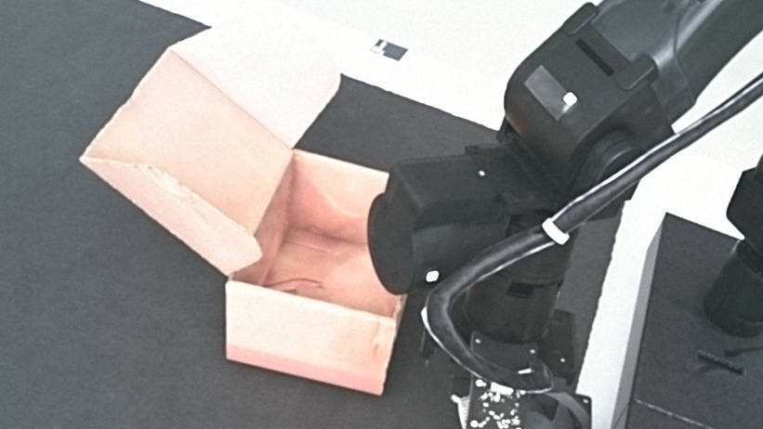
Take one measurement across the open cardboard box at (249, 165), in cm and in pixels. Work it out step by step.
Physical span ≈ 29.5 cm
Edges: (164, 52), (391, 355)
Span in pixels = √((391 - 164)² + (355 - 52)²) = 379 px
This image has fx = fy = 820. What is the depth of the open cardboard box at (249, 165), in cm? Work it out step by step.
Distance from the camera = focal length × physical span / span in pixels = 820 × 29.5 / 379 = 63.8 cm
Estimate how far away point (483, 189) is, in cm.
43.3
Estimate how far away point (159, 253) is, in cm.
70.3
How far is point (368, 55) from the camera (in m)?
1.02
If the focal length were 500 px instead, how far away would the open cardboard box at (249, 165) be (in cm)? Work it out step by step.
Distance from the camera = focal length × physical span / span in pixels = 500 × 29.5 / 379 = 38.9 cm
